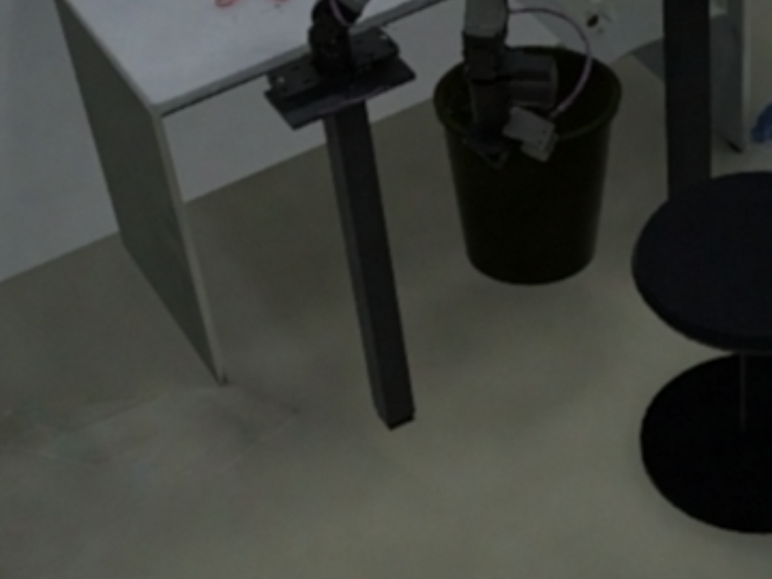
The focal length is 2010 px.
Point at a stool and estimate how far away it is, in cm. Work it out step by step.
Position in the image: (715, 427)
Edge pixels: (744, 533), (769, 171)
Size in the image = √((769 − 744)² + (533 − 171)²) = 363 px
Physical size ≈ 58.3 cm
Distance from the camera = focal length × physical size ÷ size in the image = 2010 × 58.3 ÷ 363 = 322.8 cm
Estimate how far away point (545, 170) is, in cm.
311.0
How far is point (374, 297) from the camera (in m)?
3.304
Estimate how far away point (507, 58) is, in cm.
294.0
